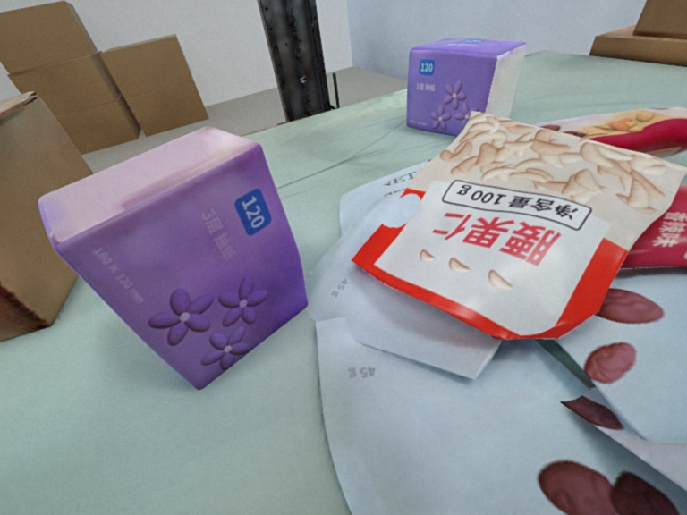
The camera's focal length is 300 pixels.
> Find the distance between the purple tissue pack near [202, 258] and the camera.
Approx. 15 centimetres
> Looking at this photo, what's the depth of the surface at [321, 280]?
Approx. 25 centimetres
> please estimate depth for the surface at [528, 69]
Approx. 61 centimetres
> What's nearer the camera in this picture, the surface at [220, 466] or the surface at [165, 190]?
The surface at [165, 190]
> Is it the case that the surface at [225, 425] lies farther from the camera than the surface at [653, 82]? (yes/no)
No
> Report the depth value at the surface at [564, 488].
Approx. 13 centimetres
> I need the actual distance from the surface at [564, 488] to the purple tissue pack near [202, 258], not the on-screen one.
Approx. 19 centimetres
